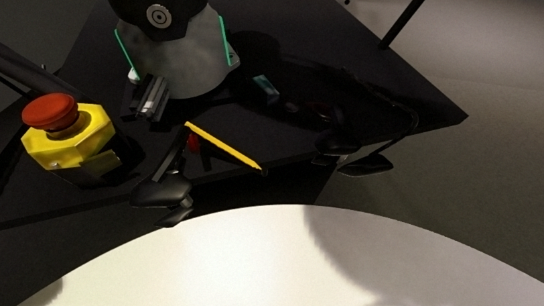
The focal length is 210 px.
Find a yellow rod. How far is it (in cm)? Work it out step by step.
Location: (227, 149)
Opposite edges: (185, 123), (261, 169)
Apparent span = sqrt((261 - 185)**2 + (169 - 123)**2) = 89 px
Actual span ~ 10.9 cm
Depth = focal length * actual span / apparent span = 210 * 10.9 / 89 = 25.7 cm
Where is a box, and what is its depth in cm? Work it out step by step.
Location: (267, 94)
Opposite edges: (253, 77), (277, 106)
Apparent span = sqrt((277 - 253)**2 + (106 - 77)**2) = 38 px
Actual span ~ 6.1 cm
Depth = focal length * actual span / apparent span = 210 * 6.1 / 38 = 33.7 cm
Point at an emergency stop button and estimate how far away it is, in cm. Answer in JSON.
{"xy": [57, 140], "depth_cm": 20.4}
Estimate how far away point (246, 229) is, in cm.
27.7
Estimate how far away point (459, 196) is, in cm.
104.3
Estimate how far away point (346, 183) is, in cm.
108.5
